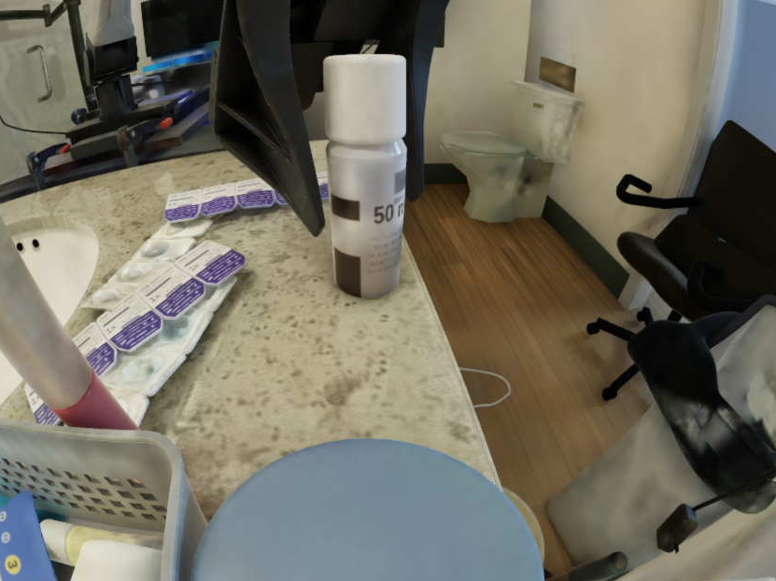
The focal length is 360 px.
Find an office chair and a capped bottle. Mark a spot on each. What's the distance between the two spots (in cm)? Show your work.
Office chair: at (752, 193), depth ~ 65.2 cm
Capped bottle: at (353, 181), depth ~ 15.2 cm
Gap in the image plane ~ 134.5 cm
Depth gap = 65.2 - 15.2 = 50.0 cm
Total distance = sqrt(gap in the image plane**2 + depth gap**2) = sqrt(134.5**2 + 50.0**2) = 143.5 cm
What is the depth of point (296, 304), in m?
0.19
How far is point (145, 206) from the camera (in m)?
0.30
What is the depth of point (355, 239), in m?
0.17
